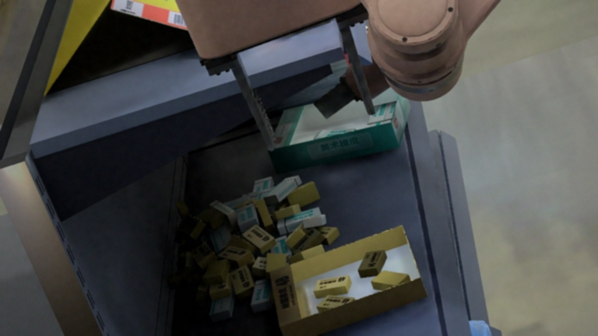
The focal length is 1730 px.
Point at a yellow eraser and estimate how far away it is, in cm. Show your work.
Location: (300, 194)
Endpoints: (288, 202), (316, 189)
Apparent size = sqrt((316 - 288)**2 + (202 - 189)**2) = 31 px
Real size ~ 3.7 cm
Depth = focal length * real size / apparent size = 1730 * 3.7 / 31 = 206.5 cm
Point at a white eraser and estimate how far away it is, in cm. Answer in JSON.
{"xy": [286, 185], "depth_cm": 204.5}
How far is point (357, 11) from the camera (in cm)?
142.7
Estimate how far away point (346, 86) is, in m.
2.084
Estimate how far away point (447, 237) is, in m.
1.920
